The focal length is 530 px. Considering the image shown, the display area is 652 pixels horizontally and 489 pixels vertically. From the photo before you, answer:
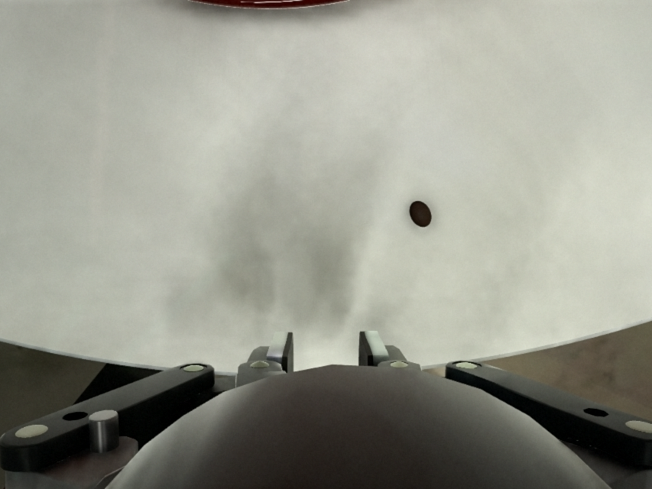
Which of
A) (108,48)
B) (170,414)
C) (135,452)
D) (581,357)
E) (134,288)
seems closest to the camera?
(135,452)

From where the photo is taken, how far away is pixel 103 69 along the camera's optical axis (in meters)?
0.20

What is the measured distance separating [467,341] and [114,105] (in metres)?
0.17

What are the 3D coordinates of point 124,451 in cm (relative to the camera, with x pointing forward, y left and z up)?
(10.5, 4.0, -4.1)

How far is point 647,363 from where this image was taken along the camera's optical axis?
102.9 centimetres

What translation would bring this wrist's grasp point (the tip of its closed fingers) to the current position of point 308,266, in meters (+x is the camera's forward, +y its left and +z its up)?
(0.018, 0.007, 0.033)

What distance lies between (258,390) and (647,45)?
0.21 meters

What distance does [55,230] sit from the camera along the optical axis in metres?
0.21

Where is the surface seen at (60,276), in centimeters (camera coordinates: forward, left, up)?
(21.5, 10.9, -1.3)

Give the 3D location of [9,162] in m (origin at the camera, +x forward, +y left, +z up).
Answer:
(0.204, 0.123, 0.032)

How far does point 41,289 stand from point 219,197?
8.4 cm

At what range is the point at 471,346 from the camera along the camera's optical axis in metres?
0.22

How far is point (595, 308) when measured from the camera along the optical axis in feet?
0.72

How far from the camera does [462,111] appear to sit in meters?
0.20

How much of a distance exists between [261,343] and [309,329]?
2.1 cm

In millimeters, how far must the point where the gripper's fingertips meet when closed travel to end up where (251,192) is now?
70

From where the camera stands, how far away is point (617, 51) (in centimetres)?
19.8

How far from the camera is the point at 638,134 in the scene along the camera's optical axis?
205 mm

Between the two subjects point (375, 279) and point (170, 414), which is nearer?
point (170, 414)

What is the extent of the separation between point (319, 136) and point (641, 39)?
0.403 ft

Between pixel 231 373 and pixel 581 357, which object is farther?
pixel 581 357

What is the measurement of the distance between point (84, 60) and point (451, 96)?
13.8cm

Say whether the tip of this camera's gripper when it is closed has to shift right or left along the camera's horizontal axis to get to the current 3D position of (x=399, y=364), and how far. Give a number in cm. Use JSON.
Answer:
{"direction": "right", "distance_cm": 2.1}

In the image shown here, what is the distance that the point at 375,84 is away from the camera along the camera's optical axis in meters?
0.20

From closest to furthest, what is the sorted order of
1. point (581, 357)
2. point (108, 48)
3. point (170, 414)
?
point (170, 414) → point (108, 48) → point (581, 357)

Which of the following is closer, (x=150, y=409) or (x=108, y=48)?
(x=150, y=409)

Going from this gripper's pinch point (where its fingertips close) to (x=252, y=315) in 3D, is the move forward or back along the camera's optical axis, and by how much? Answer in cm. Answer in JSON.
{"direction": "forward", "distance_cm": 2.3}
